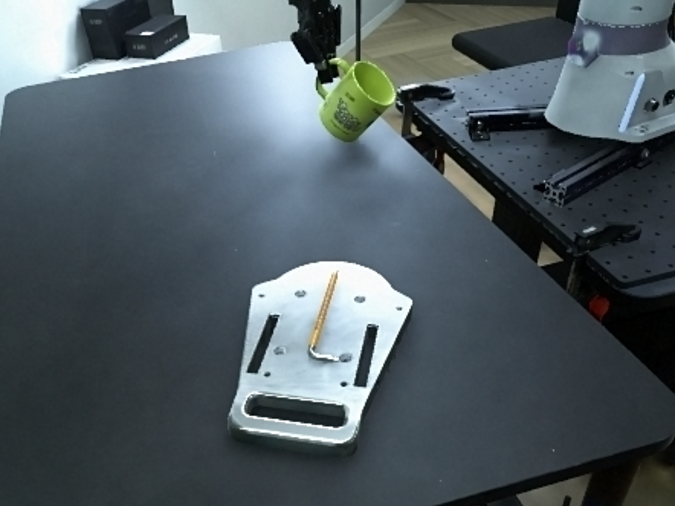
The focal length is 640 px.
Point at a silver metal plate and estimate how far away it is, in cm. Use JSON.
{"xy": [298, 303], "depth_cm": 73.9}
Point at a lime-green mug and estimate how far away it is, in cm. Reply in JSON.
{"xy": [361, 101], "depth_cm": 99.4}
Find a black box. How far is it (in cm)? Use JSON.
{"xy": [104, 34], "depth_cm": 188.7}
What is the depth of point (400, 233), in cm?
87.0
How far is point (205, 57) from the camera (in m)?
1.50
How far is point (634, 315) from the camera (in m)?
1.24
